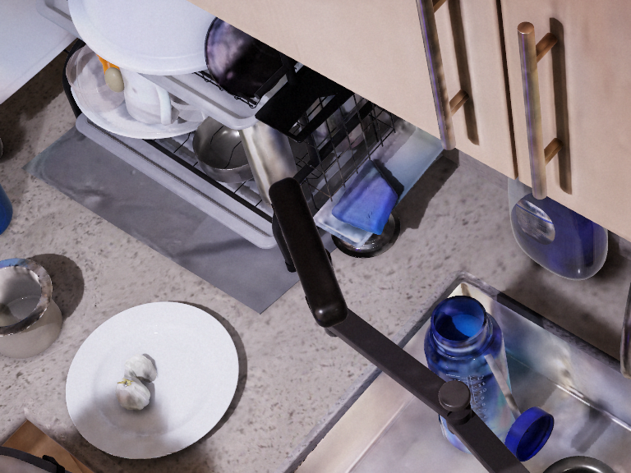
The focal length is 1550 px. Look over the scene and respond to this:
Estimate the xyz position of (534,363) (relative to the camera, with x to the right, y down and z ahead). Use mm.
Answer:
(286, 166, 2029)

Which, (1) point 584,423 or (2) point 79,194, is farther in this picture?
(2) point 79,194

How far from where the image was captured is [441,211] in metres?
2.023

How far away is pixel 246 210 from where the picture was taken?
2.026m

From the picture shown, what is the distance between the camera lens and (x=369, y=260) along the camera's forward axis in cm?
199.9

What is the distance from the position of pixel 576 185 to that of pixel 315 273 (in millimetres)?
283

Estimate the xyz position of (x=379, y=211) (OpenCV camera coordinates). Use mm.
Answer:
(80, -31, 1916)

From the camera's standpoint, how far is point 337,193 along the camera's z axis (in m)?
1.969

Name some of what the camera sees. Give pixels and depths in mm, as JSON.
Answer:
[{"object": "garlic", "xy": [134, 395], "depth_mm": 1902}, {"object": "blue bottle cap", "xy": [531, 437], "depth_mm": 1849}, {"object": "white plate", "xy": [95, 411], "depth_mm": 1923}, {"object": "blue slab", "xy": [367, 186], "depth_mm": 1947}]

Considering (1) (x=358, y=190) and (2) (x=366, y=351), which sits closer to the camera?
(2) (x=366, y=351)

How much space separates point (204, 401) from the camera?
6.257ft

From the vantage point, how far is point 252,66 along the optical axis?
179.3cm

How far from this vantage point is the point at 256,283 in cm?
200.5

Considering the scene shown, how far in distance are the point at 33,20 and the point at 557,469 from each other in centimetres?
89.8

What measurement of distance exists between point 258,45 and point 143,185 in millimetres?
402

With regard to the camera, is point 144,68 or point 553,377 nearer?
point 144,68

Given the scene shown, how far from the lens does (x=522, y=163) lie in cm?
128.4

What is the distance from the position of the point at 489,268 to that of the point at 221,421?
388mm
